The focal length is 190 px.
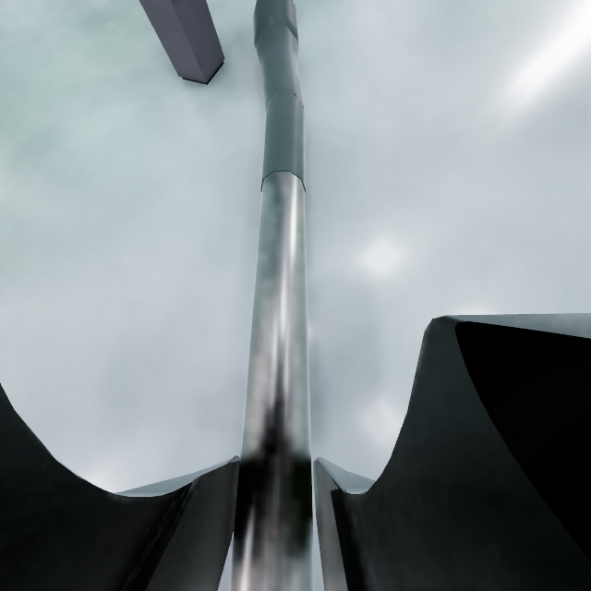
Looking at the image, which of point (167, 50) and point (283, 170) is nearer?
point (283, 170)

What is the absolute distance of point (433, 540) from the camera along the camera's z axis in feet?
0.054

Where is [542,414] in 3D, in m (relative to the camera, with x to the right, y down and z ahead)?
(0.026, 0.013, 0.020)

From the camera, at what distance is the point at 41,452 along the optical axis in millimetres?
22

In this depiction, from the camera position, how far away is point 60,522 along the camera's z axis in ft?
0.079

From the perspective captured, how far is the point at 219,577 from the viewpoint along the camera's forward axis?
2.50 inches

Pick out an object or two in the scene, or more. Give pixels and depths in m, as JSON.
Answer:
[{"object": "silver vacuum wand", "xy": [259, 560], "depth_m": 0.063}]

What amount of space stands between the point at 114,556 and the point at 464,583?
50mm

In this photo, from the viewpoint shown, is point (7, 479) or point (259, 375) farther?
point (259, 375)

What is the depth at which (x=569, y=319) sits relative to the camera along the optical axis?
13 mm

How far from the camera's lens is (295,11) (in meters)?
0.178

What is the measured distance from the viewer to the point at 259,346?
9.0cm

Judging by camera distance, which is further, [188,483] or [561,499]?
[188,483]

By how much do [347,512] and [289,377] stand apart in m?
0.046

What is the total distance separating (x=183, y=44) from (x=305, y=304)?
0.981ft

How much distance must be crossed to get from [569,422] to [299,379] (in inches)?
2.97

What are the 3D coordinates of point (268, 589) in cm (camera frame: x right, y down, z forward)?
(-0.9, 9.4, 6.1)

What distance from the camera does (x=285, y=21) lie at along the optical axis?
172mm
